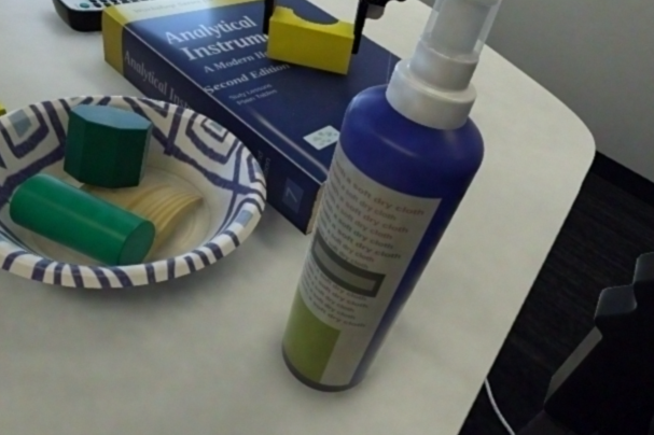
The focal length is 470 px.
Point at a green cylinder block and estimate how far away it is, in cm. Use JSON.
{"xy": [98, 229], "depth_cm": 22.3}
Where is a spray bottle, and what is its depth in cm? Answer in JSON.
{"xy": [384, 260], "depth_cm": 16.6}
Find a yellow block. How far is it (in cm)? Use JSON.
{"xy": [308, 39], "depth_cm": 34.9}
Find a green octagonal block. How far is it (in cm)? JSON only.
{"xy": [111, 135], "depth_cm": 25.2}
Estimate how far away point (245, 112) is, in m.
0.311
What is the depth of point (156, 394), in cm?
20.9
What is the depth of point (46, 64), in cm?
36.5
